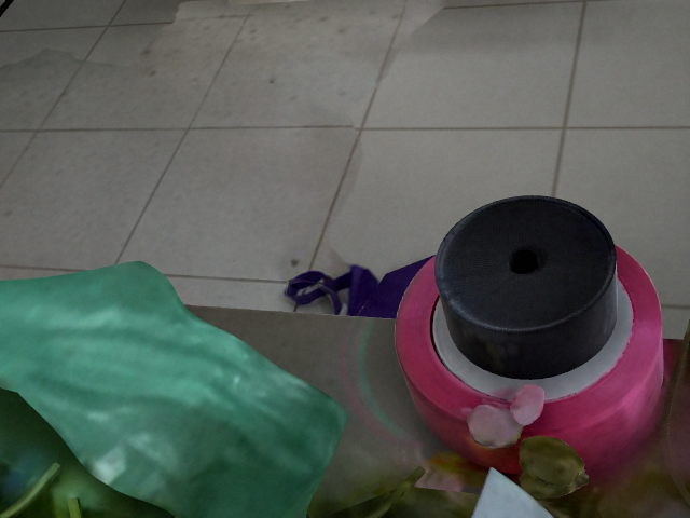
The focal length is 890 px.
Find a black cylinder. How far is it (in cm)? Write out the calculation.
Location: (498, 304)
Endpoints: (523, 195), (529, 379)
Apparent span = sqrt((529 - 523)^2 + (379 - 195)^2) = 184 px
True span: about 5.6 cm
Depth = focal length * true span / apparent span = 890 * 5.6 / 184 = 27.1 cm
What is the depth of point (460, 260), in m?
0.260
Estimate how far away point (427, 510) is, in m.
0.246
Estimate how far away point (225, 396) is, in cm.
20.0
